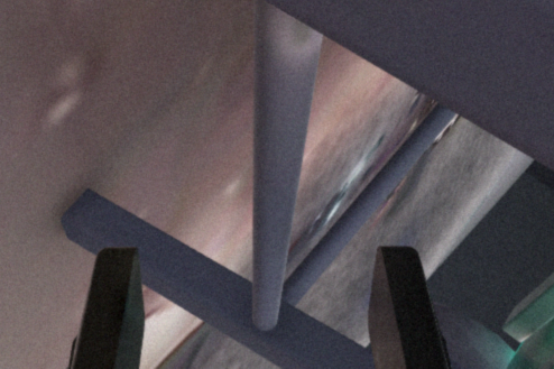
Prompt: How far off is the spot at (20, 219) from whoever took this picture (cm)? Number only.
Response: 23.1

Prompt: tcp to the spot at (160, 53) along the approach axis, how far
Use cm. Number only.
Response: 11.7

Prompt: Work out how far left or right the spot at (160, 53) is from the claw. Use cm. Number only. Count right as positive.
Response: -3.1

